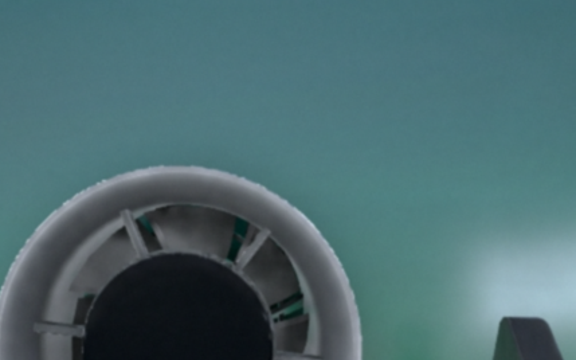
Q1. Compare the depth of the spot at column 277, row 328 and the spot at column 277, row 11; which is closer to the camera?
A1. The spot at column 277, row 328

Q2. Q: distance between the spot at column 277, row 328 and the spot at column 510, row 139?
A2. 7.5 centimeters

Q3. Distance of the spot at column 510, row 139 from the lens?
A3. 20.2 centimeters

Q4. Where along the depth axis is the spot at column 334, row 223, counting from the camera?
A4. 20.0 centimeters

Q5. Find the depth of the spot at column 98, row 12.
A5. 20.9 centimeters

Q6. Is the spot at column 293, row 177 at less than 40 centimeters from the camera?
A6. Yes

Q7. How much distance separates the camera from the spot at column 488, row 20?
A7. 20.7 centimeters

